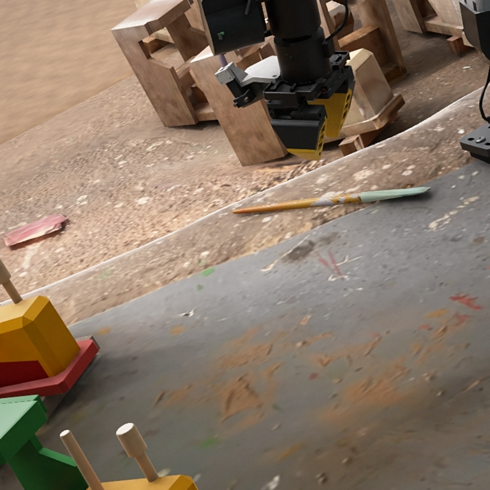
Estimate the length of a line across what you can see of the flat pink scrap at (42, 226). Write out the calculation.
Physical size ≈ 8.9 cm
Endpoints: (4, 240), (66, 218)
Size in pixels = sqrt((66 - 4)^2 + (240 - 218)^2) = 66 px
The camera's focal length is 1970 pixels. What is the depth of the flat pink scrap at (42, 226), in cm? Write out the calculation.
Distance from the camera = focal length * physical size / size in pixels = 1970 * 8.9 / 66 = 265.7 cm
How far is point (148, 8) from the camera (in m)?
2.879
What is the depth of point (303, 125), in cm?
218.1
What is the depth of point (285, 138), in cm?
220.2
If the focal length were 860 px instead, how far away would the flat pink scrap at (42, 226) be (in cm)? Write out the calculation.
Distance from the camera = focal length * physical size / size in pixels = 860 * 8.9 / 66 = 116.0 cm
